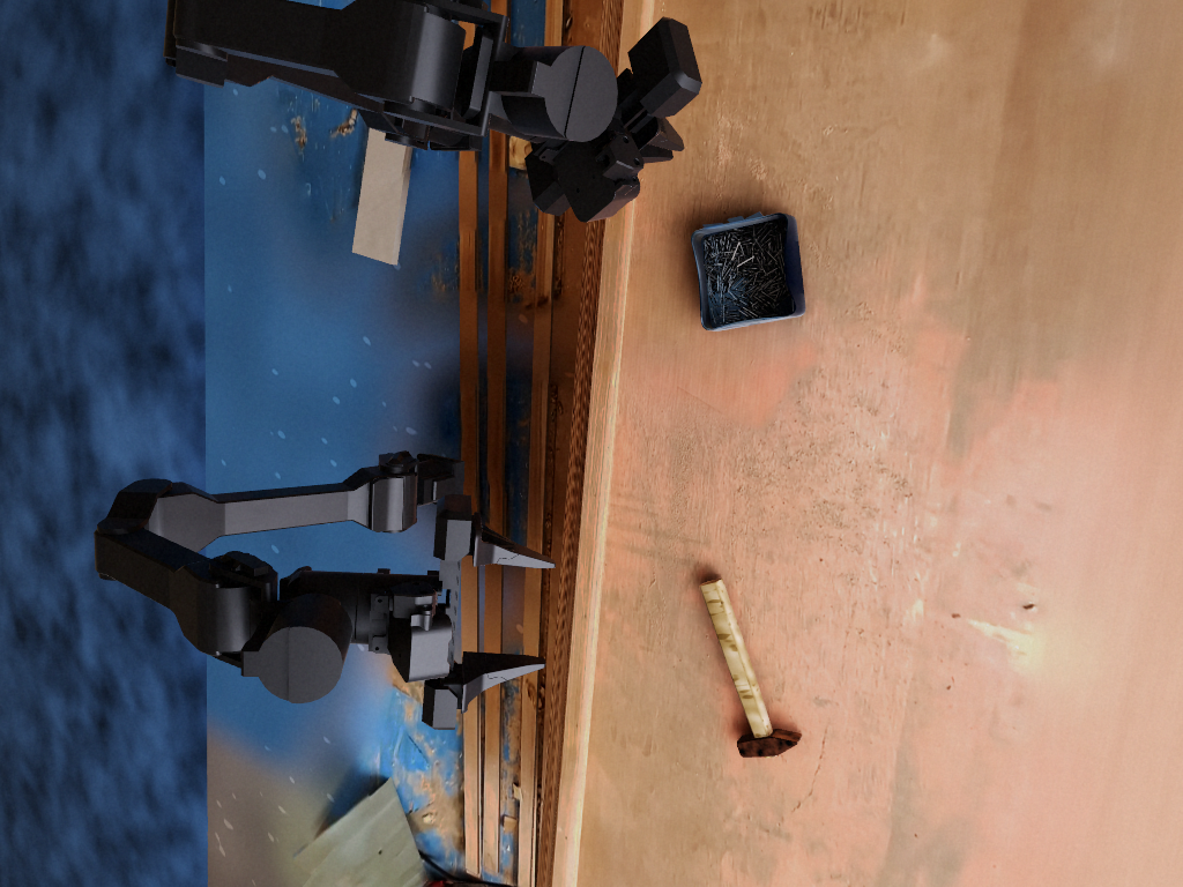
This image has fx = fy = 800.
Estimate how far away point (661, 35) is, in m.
0.577
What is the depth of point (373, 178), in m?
1.488
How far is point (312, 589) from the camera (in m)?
0.620
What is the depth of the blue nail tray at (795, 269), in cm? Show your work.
True size ~ 11.1 cm
Edges: (741, 216), (755, 324)
Size in pixels = sqrt((755 - 741)**2 + (324 - 216)**2) = 109 px
Distance from the camera = focal length * true size / size in pixels = 800 * 11.1 / 109 = 81.5 cm
